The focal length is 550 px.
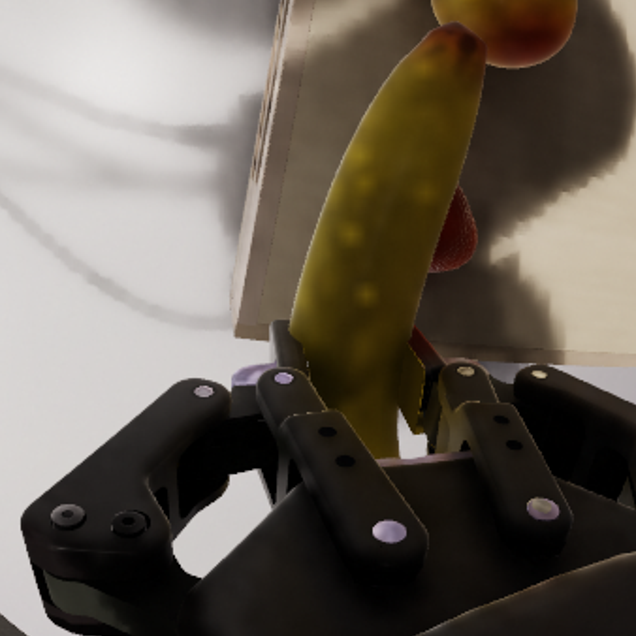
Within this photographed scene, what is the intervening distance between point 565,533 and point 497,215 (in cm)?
19.3

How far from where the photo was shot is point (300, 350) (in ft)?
0.482

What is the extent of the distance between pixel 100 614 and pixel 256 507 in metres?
0.282

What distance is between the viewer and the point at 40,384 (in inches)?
11.34

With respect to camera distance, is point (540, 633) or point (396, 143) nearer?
point (540, 633)

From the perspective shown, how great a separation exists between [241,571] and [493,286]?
0.702 feet

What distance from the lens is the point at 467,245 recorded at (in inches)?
8.28

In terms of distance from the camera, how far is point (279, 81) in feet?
0.670

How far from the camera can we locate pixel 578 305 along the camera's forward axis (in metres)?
0.275

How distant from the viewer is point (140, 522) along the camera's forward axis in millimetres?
76

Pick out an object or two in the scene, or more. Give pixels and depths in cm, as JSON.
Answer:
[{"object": "yellow banana", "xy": [354, 362], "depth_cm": 14.8}]

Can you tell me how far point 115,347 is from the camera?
28.8 centimetres

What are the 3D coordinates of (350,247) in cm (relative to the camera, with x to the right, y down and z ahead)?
(0.8, -1.8, 14.0)

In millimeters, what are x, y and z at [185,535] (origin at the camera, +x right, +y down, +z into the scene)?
(-84, 149, 347)

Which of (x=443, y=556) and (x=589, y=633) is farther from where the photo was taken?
(x=443, y=556)

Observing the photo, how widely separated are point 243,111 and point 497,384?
18.7 centimetres

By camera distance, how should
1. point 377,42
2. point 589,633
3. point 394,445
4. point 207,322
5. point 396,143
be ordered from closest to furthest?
point 589,633 → point 396,143 → point 394,445 → point 377,42 → point 207,322

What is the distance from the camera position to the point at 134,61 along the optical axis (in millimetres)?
235
